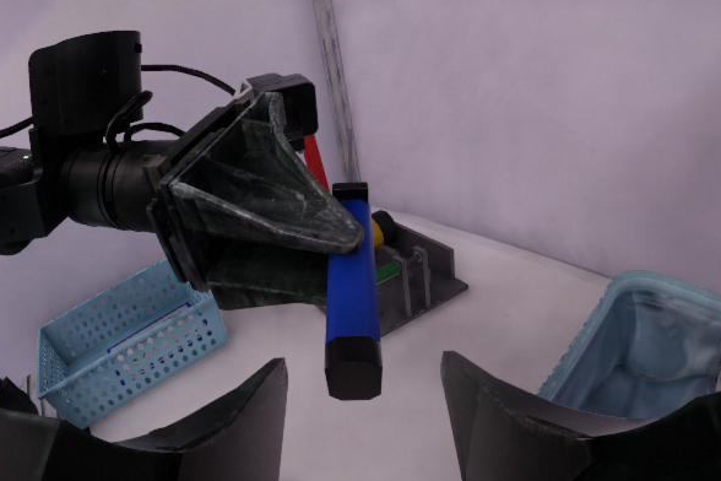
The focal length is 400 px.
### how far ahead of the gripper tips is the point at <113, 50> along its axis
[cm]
13.5 cm.

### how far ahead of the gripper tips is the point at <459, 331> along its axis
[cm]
23.0 cm.

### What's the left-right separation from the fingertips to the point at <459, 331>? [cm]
Right 13.1 cm.

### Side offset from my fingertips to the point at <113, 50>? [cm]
Left 13.9 cm.

